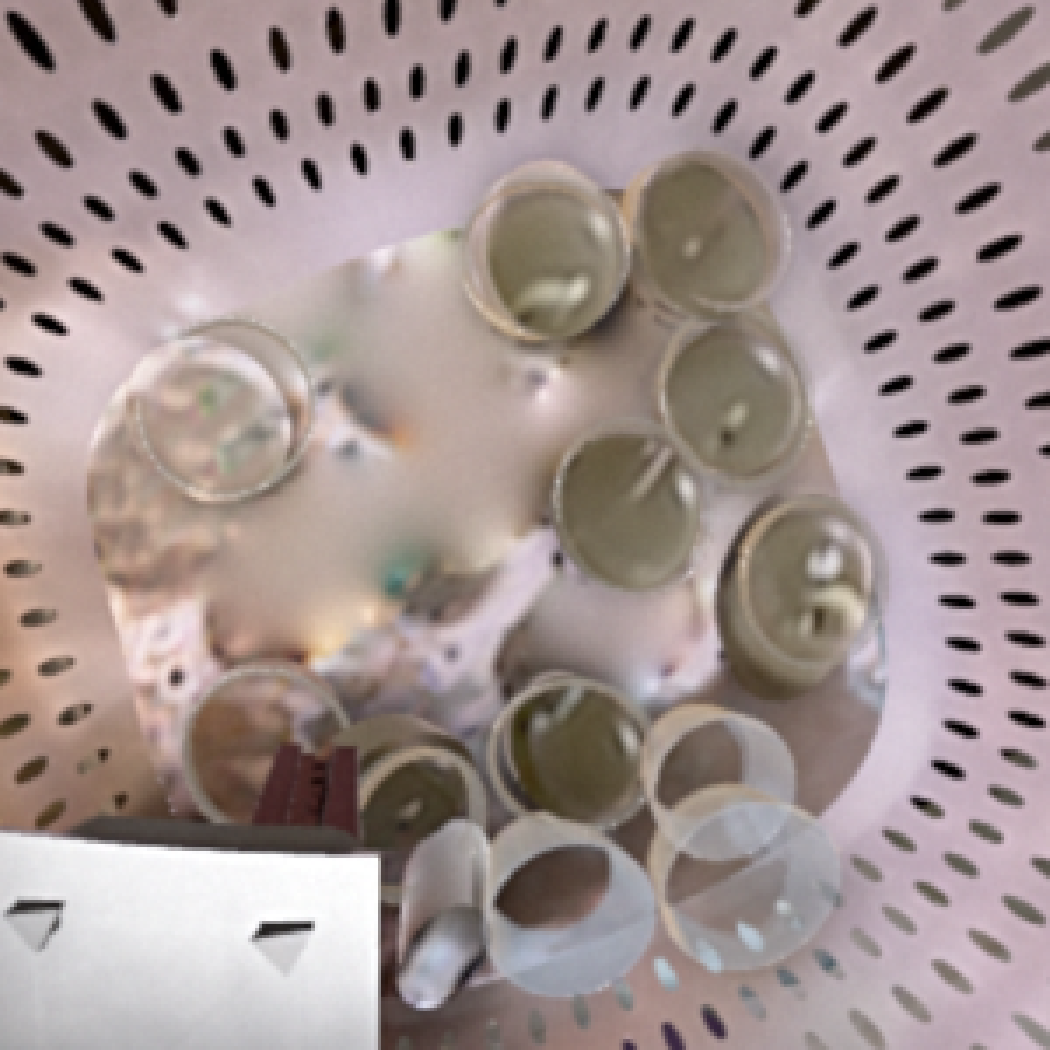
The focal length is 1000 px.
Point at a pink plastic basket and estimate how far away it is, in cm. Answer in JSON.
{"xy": [400, 540], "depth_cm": 25.3}
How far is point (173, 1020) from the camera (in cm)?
5.4
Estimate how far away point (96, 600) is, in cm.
24.4
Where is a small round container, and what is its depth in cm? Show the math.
Location: (614, 519)
Edge pixels: (576, 566), (692, 449)
Size in pixels = sqrt((692 - 576)**2 + (566 - 449)**2) = 165 px
True size ~ 4.1 cm
Depth = focal length * true size / size in pixels = 1000 * 4.1 / 165 = 24.8 cm
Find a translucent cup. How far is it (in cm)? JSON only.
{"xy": [617, 925], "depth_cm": 23.5}
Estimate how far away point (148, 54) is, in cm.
18.5
